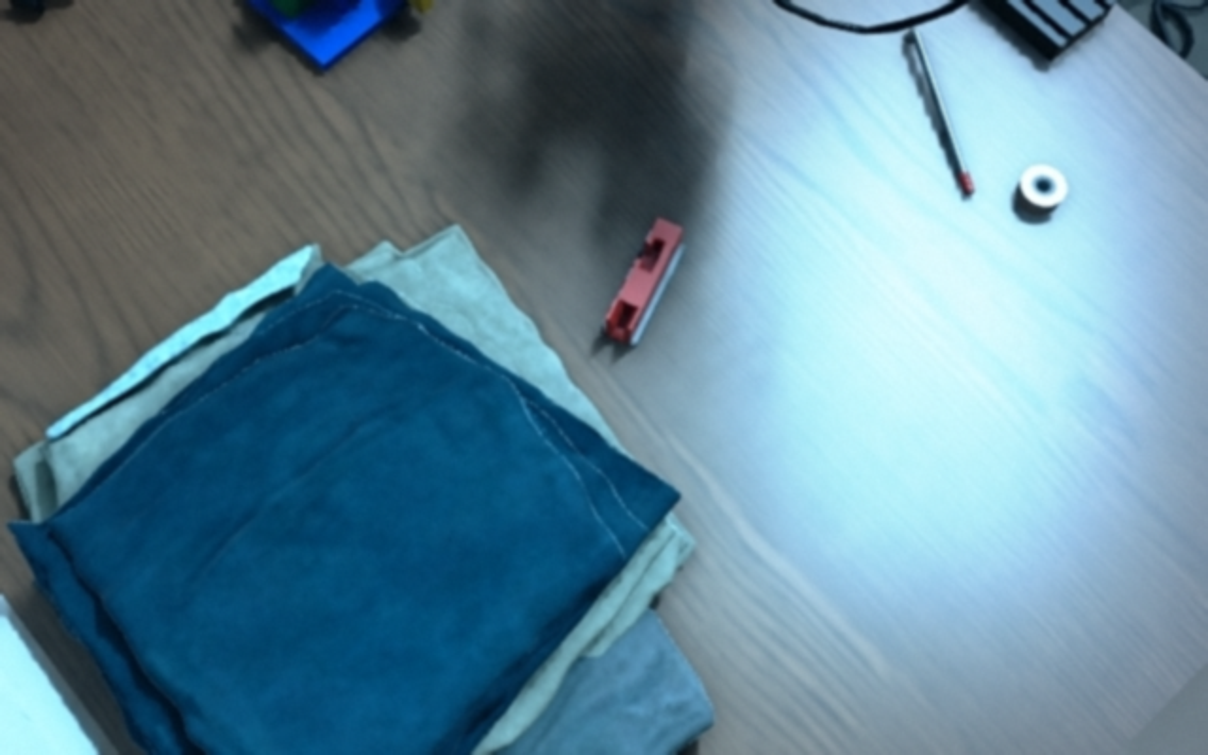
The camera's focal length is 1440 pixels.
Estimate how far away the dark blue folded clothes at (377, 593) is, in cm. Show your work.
Physical span: about 25.5 cm
Edge pixels: (157, 412), (511, 704)
Apparent span = sqrt((511 - 157)^2 + (704 - 412)^2) = 459 px
Depth = focal length * physical span / apparent span = 1440 * 25.5 / 459 = 80.0 cm
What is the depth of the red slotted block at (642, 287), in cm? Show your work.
Physical span: about 8.4 cm
Edge pixels: (616, 341), (674, 224)
Apparent span = sqrt((674 - 616)^2 + (341 - 224)^2) = 131 px
Depth = focal length * physical span / apparent span = 1440 * 8.4 / 131 = 92.3 cm
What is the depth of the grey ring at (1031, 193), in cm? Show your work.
Physical span: about 3.3 cm
Edge pixels: (1026, 211), (1054, 169)
Apparent span = sqrt((1054 - 1026)^2 + (211 - 169)^2) = 50 px
Depth = focal length * physical span / apparent span = 1440 * 3.3 / 50 = 95.0 cm
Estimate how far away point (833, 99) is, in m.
0.986
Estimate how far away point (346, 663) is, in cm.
72.4
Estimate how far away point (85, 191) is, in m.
0.937
